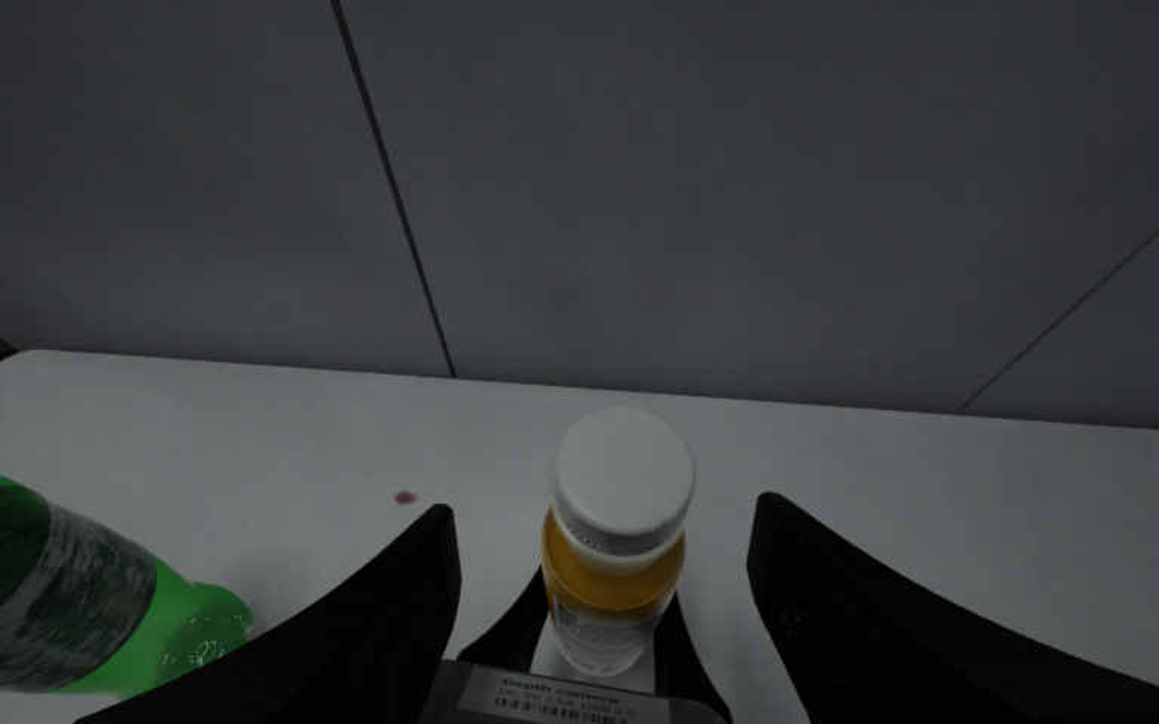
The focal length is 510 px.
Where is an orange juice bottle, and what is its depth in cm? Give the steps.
Pixel: (584, 599)
Edges: (543, 570), (674, 592)
Span in the image = √((674 − 543)² + (592 − 570)²) = 133 px
Real span ≈ 4.4 cm
Depth = focal length × real span ÷ span in the image = 510 × 4.4 ÷ 133 = 16.9 cm
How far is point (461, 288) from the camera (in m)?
0.35
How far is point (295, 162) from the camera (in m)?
0.28
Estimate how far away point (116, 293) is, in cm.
38.5
